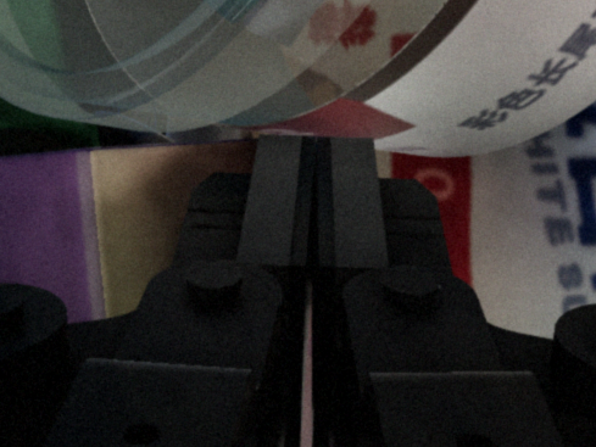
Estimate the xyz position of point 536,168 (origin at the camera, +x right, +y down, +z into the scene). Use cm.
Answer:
(3.5, -0.8, 19.0)

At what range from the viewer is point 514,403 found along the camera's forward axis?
9.2 cm

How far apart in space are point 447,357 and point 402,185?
0.047 metres

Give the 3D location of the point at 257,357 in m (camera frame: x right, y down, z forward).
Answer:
(-0.003, 0.011, 0.106)

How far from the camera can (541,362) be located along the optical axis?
11.6 cm

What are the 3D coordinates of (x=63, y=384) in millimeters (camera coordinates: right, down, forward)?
(-20, 14, 111)

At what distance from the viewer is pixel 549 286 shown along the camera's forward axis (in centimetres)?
19.0

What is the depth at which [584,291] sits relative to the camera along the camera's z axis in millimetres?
188

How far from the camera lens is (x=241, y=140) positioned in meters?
0.169

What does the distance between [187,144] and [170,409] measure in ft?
0.234

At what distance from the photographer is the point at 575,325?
11.2cm

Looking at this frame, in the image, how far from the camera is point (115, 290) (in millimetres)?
143

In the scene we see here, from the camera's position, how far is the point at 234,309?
0.113 metres

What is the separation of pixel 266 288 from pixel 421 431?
0.105 ft

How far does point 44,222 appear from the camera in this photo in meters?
0.145

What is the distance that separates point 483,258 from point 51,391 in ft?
0.320
